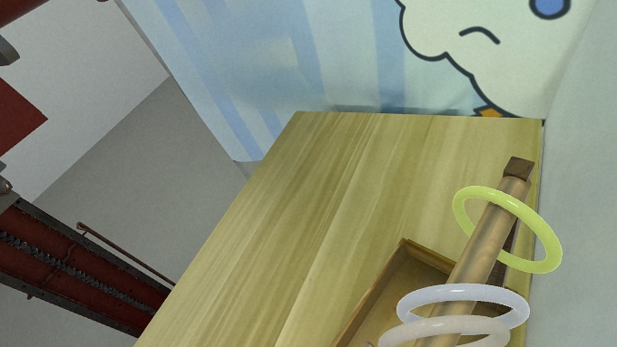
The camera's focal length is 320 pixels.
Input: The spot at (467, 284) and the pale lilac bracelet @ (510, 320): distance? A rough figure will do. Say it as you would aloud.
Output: two inches
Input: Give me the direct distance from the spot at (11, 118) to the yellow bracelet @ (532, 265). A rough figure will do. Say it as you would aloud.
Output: twenty-two inches
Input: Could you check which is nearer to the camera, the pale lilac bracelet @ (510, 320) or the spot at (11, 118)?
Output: the pale lilac bracelet @ (510, 320)
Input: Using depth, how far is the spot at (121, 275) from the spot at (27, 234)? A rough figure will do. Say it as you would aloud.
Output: nine inches
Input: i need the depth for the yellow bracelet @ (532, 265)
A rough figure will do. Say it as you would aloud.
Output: eight inches
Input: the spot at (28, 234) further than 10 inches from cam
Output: yes
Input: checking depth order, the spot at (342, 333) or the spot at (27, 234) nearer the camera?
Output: the spot at (342, 333)
